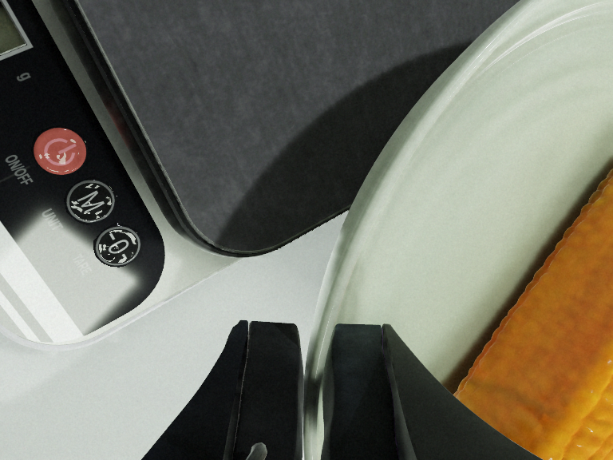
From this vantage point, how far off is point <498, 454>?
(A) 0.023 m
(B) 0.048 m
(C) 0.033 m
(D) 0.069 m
(D)
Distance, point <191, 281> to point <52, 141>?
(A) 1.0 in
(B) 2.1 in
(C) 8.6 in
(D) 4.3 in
(B)
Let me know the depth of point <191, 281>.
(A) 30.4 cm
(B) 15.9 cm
(B)
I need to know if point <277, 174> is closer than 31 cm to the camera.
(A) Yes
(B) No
(A)
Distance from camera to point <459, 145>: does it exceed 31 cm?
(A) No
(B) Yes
(A)
